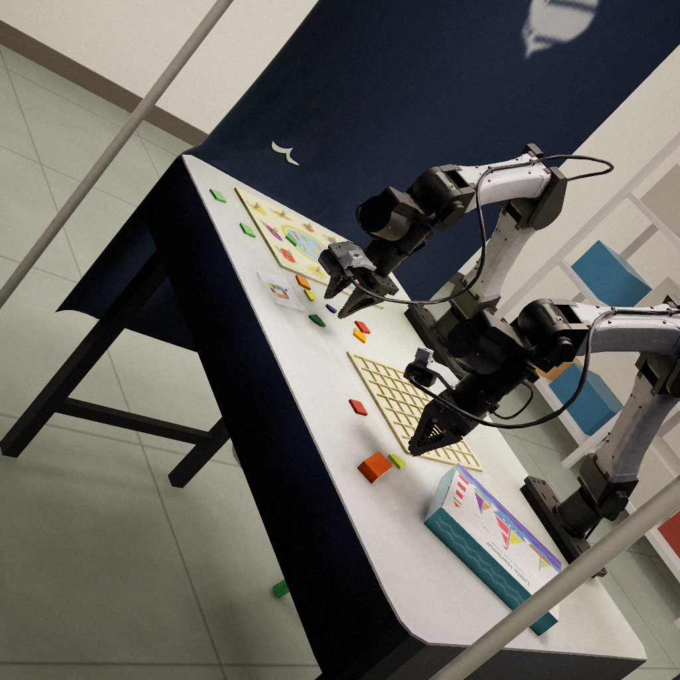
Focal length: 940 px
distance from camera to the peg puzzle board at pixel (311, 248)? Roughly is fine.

179 cm

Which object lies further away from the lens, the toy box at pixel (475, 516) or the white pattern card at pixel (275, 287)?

the white pattern card

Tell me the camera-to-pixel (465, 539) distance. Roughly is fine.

127 cm

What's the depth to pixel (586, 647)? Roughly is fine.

136 cm

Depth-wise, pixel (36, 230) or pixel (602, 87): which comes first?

pixel (602, 87)

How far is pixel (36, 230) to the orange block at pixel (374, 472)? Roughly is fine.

178 cm

